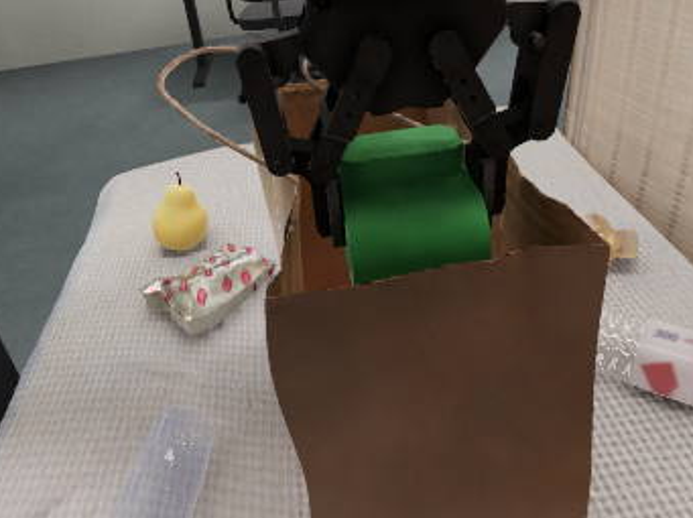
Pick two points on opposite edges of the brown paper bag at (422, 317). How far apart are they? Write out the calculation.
Real size ≈ 14.8 cm
Endpoints: (270, 364), (607, 262)
Size in pixels = √((607 − 270)² + (364 − 262)²) = 352 px
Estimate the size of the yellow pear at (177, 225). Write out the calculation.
Real size ≈ 7.9 cm
Endpoints: (166, 247), (195, 194)
Size in pixels = √((195 − 166)² + (247 − 194)²) = 60 px
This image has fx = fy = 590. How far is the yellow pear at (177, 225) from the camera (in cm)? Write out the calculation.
Depth = focal length × real size ÷ size in pixels = 590 × 7.9 ÷ 60 = 77.7 cm
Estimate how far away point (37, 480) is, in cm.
51.2
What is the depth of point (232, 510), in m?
0.463
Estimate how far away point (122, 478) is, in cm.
50.3
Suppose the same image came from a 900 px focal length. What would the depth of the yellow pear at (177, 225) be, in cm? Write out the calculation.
Depth = focal length × real size ÷ size in pixels = 900 × 7.9 ÷ 60 = 118.5 cm
